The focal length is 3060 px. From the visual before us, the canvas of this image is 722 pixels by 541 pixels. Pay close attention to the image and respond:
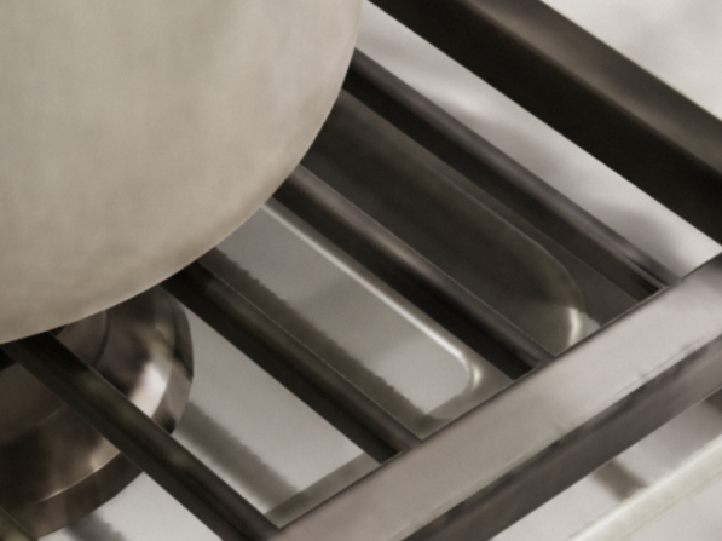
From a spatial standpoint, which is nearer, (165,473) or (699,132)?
(165,473)

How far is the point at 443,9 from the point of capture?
0.67 meters

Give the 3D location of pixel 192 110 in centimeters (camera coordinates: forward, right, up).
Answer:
(53.9, -3.0, 2.8)

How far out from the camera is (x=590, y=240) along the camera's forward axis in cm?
61.0

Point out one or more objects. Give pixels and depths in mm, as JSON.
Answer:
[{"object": "hob grate", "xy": [663, 137], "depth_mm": 635}]

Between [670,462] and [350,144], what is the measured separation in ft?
0.40

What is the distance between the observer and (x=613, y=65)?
25.64 inches

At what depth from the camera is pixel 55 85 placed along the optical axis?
51.5cm

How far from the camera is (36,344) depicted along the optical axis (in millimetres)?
580

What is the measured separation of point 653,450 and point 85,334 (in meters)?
0.12

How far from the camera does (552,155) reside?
2.280 feet

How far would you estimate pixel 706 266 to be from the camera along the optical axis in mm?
604

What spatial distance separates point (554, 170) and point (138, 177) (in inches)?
6.80

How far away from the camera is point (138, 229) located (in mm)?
548

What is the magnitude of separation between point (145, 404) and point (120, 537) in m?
0.03

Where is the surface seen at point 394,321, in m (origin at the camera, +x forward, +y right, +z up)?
(0.678, 0.008, -0.011)

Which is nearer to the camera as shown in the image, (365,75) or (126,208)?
(126,208)
